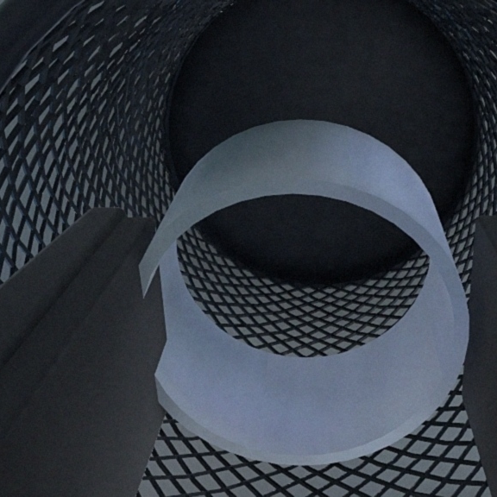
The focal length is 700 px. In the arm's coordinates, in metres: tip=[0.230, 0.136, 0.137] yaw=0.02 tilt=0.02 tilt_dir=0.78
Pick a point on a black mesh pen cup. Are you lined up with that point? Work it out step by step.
Black mesh pen cup: pixel (399, 84)
Going straight down, the gripper lands at: (318, 128)
Error right in the image ≈ 0.018 m
Error up in the image ≈ 0.011 m
Image right, in the arm's axes = (cos(yaw), sin(yaw)) = (cos(0.02), sin(0.02)) = (1.000, 0.020)
Image up, in the arm's axes = (-sin(yaw), cos(yaw)) = (-0.020, 1.000)
Move = error right × image right + error up × image up = 0.018 × (1.000, 0.020) + 0.011 × (-0.020, 1.000) = (0.018, 0.011) m
Target = tip + move = (0.230, 0.136) + (0.018, 0.011) = (0.248, 0.147) m
Length of the move = √(0.018² + 0.011²) = 0.021 m
Lined up (within 0.02 m)? 0.021 ≥ 0.02, so no
